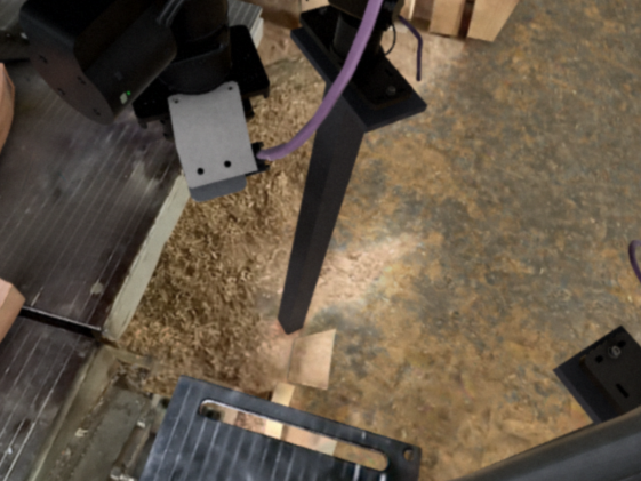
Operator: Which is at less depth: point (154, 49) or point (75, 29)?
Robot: point (75, 29)
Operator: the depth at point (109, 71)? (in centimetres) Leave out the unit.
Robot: 28.4
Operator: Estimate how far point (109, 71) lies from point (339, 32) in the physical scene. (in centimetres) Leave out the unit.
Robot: 49.1
